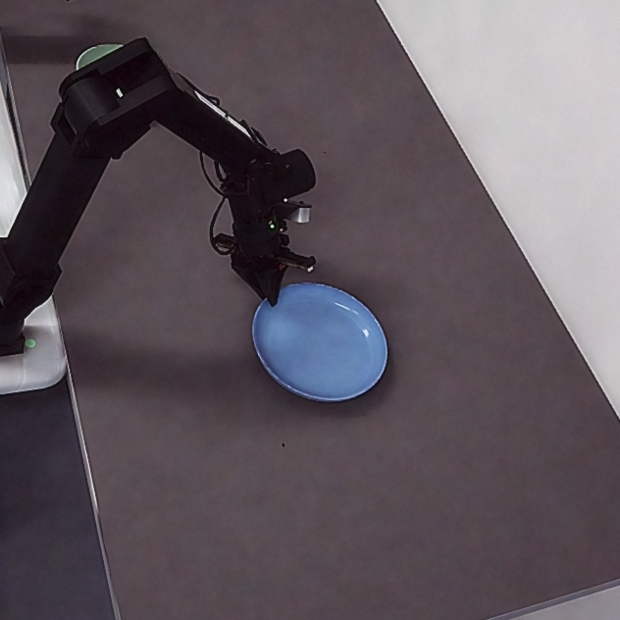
How wide must the gripper open to fit around the blue plate at (317, 335) (feet)? Tell me briefly. About 0.6ft, judging by the image.
Please tell me the depth of the blue plate at (317, 335) as seen from the camera. Answer in feet. Tell me briefly. Roughly 4.9ft.
